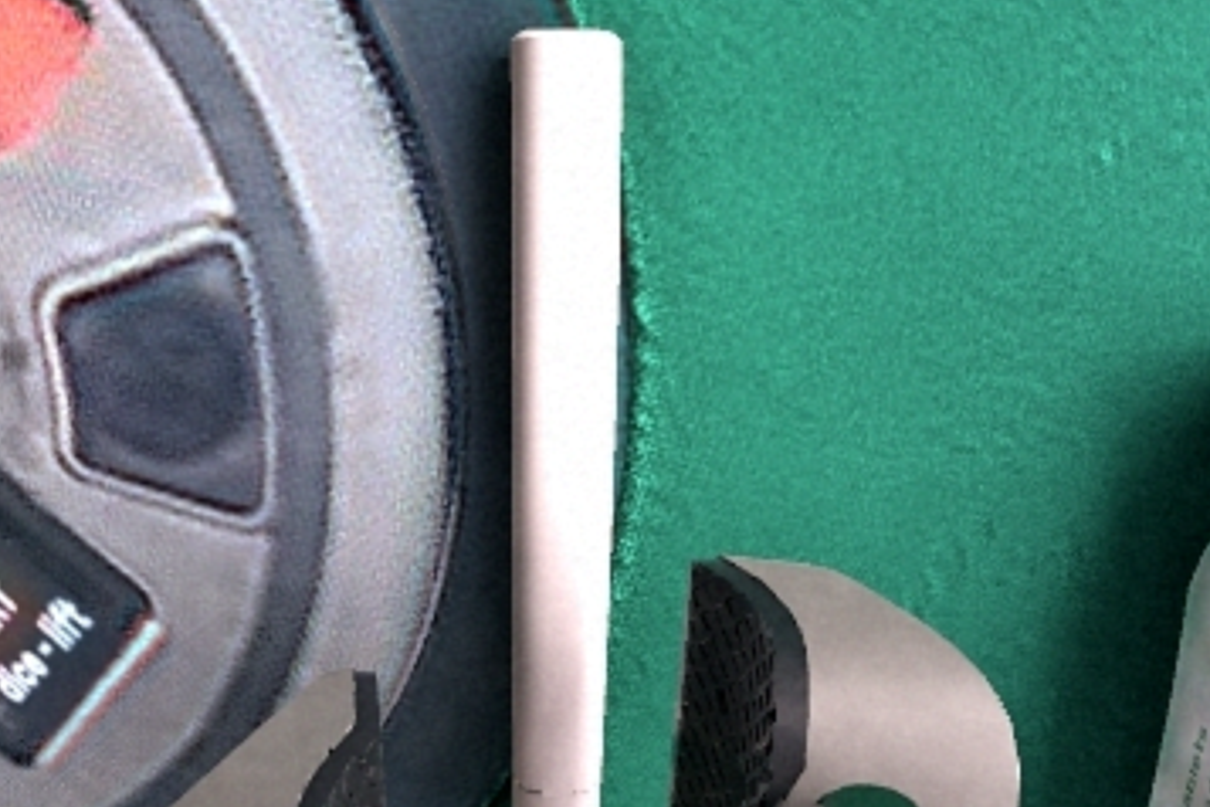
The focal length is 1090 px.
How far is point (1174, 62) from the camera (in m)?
0.11
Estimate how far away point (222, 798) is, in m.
0.09
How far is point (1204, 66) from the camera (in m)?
0.11
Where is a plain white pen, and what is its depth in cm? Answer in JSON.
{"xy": [571, 734], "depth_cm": 13.2}
